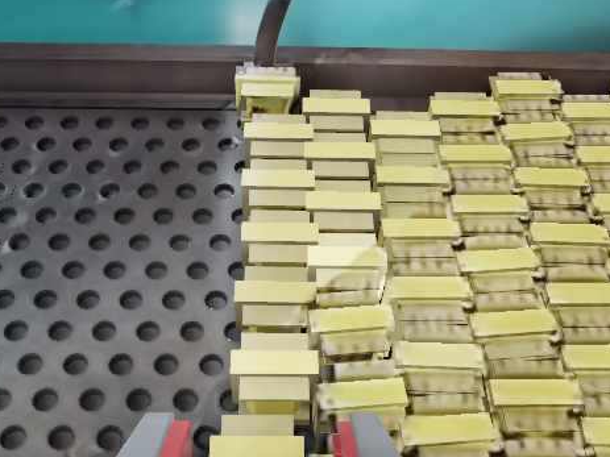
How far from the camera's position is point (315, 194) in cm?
18.1

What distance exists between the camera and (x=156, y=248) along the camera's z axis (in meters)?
0.19

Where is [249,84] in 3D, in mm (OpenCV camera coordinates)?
(-15, -39, 208)

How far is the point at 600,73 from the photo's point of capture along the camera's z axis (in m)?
0.22

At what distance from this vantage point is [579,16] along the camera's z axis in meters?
0.27

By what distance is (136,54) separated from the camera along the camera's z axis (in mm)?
212

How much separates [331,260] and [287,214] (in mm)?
17

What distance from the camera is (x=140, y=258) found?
0.607 ft

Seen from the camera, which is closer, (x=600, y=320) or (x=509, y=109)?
(x=600, y=320)

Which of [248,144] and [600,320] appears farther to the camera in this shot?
[248,144]

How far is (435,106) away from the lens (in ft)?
0.67

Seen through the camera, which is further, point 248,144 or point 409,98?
point 409,98

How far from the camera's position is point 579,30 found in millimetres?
259

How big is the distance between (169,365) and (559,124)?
0.383ft

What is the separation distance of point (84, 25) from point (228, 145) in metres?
0.08

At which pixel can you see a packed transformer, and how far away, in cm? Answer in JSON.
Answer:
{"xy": [573, 286], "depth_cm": 16.8}

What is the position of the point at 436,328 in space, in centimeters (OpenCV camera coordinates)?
(2.8, 2.1, 16.1)
